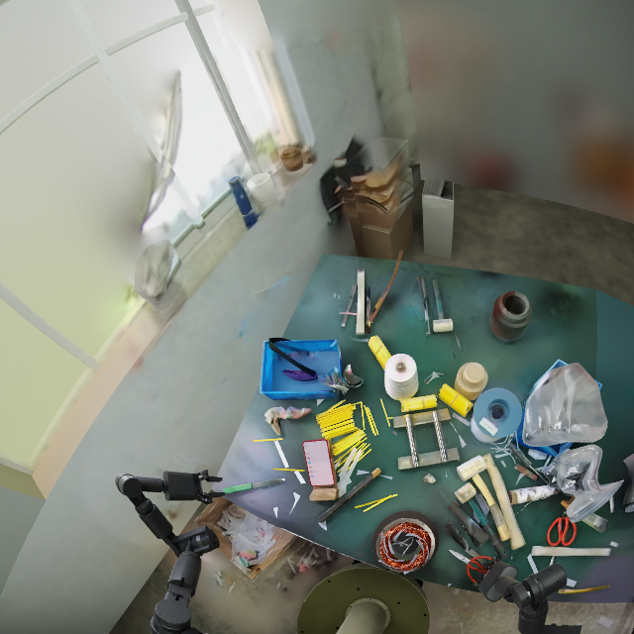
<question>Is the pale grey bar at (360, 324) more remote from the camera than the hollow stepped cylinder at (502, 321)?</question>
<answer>yes</answer>
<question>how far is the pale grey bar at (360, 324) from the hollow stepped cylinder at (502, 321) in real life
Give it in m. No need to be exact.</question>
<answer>The distance is about 0.55 metres.</answer>
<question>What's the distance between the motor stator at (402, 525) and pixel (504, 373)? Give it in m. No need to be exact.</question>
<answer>About 0.65 metres.</answer>
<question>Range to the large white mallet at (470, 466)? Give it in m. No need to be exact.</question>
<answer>That's 0.85 metres.</answer>
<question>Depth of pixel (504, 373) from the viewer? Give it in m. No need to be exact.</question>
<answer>About 1.03 metres.</answer>
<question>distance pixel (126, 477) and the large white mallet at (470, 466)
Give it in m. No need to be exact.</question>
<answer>Estimated: 1.00 metres.</answer>
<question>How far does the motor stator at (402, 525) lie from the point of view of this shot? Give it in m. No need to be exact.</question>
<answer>I'd estimate 0.70 metres.</answer>
